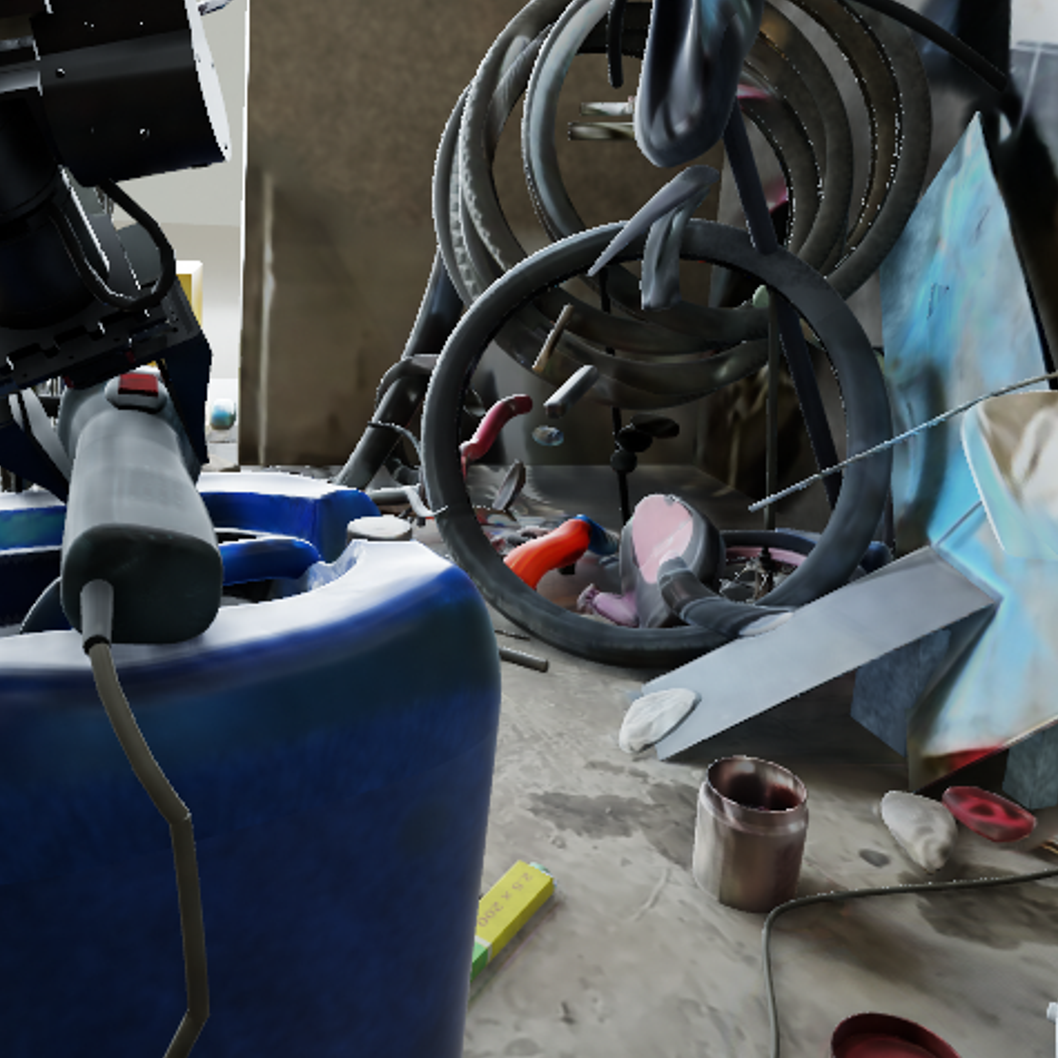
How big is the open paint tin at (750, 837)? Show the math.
True size ~ 13.4 cm
Opposite edges: (744, 910), (757, 759)
Size in pixels = sqrt((757 - 744)**2 + (910 - 759)**2) = 152 px
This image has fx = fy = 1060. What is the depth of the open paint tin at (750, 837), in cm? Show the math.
Depth = focal length * true size / size in pixels = 1060 * 13.4 / 152 = 93.4 cm
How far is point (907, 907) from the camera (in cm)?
97.5
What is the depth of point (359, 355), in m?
2.236
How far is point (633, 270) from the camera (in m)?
2.346
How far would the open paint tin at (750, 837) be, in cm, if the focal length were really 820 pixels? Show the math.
Depth = focal length * true size / size in pixels = 820 * 13.4 / 152 = 72.3 cm
